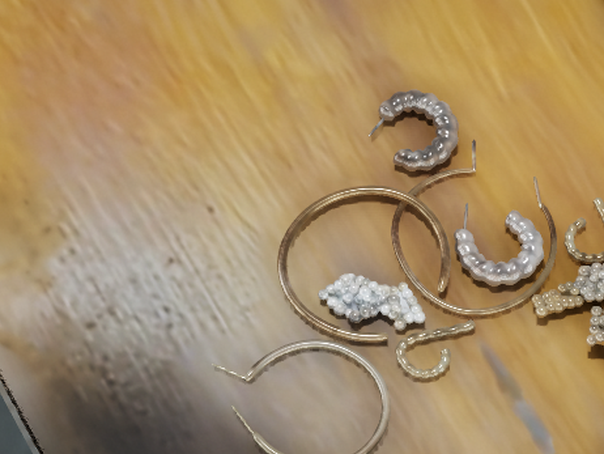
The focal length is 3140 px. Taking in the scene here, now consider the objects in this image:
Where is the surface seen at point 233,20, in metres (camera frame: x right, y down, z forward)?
(-0.024, -0.071, 1.080)

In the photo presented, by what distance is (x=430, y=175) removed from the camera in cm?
105.0

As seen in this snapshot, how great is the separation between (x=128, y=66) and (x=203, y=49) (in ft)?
0.087

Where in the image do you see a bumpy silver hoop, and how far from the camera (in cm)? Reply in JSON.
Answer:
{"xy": [534, 250], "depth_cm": 102.7}

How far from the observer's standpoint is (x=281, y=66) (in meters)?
1.071

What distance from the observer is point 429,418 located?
1.002m

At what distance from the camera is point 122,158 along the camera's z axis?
104.9 cm

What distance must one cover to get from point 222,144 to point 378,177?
5.4 centimetres

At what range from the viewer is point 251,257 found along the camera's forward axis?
1031mm

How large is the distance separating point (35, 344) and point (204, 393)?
0.057 m

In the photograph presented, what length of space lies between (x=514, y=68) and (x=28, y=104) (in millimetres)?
166

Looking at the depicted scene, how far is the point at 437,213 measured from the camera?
41.02 inches

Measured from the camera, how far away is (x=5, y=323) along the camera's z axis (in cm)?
101.4

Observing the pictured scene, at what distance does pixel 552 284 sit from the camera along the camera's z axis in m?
1.029

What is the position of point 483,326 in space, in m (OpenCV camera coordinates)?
(0.059, 0.032, 1.020)

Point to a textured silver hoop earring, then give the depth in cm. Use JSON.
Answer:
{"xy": [445, 149], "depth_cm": 104.7}

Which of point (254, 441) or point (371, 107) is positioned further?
point (371, 107)

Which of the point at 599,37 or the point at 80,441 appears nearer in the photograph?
the point at 80,441
